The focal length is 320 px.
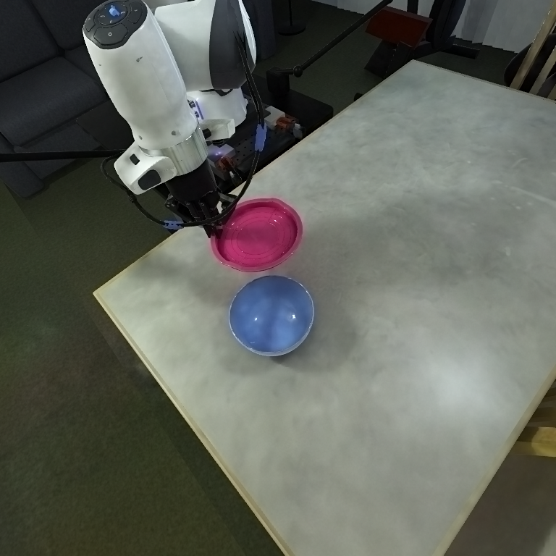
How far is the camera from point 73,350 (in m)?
1.497

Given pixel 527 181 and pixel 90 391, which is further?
pixel 90 391

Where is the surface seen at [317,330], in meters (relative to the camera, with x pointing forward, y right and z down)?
(0.605, 0.075, 0.099)

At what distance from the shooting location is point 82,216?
1.985m

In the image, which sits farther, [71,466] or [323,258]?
[71,466]

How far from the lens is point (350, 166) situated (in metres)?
0.832

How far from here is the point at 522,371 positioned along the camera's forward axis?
52.5 cm

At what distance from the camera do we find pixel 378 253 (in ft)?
2.230

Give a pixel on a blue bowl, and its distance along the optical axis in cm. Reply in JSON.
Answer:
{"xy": [253, 312], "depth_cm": 62.1}

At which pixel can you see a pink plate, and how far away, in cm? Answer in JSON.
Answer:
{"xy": [255, 229], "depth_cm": 62.7}

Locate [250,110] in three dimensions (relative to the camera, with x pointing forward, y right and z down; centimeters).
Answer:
(93.5, -8.1, -49.0)

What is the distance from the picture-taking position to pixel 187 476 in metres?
1.168

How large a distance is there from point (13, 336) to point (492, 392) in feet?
6.457

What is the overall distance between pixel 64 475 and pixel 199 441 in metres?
0.530

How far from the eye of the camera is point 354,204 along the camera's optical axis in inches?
29.93

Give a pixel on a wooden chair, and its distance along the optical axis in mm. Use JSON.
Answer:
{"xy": [552, 18], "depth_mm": 1062}

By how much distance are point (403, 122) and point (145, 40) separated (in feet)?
2.554

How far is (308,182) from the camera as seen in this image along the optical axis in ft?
2.684

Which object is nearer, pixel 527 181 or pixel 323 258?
pixel 323 258

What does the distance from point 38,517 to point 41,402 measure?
42.5cm
